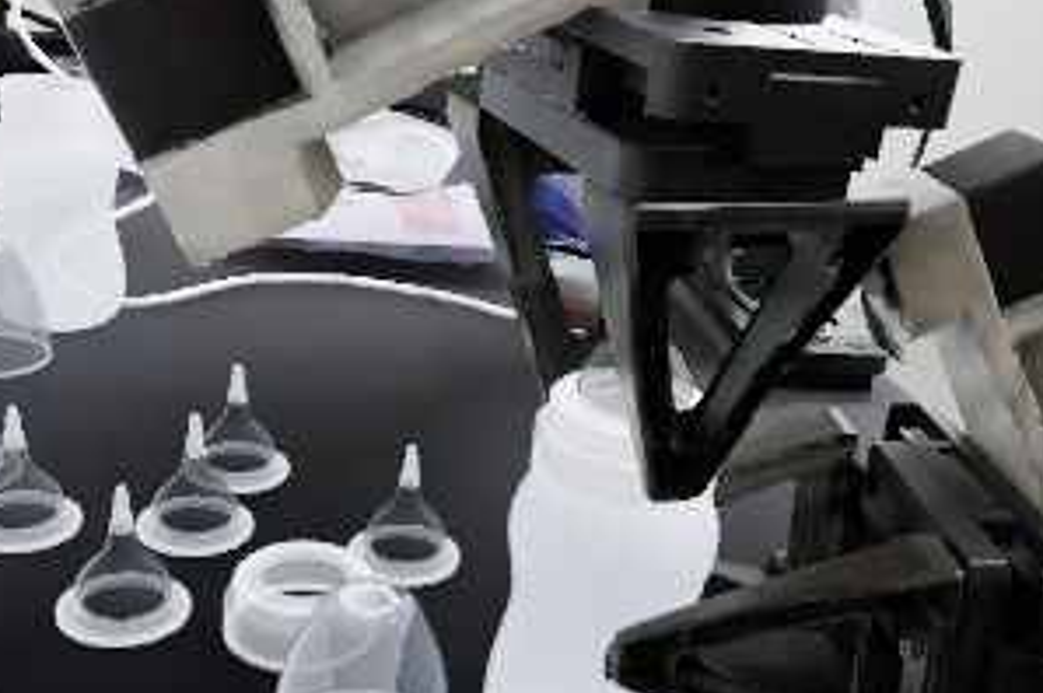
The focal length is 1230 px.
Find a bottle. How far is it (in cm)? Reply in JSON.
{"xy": [47, 155], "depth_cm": 48.9}
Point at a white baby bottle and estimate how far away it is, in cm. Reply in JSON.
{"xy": [561, 656], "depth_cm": 28.7}
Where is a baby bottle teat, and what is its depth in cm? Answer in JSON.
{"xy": [229, 439], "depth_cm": 42.4}
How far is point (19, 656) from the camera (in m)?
0.329
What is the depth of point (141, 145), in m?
0.196
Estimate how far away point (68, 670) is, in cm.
32.7
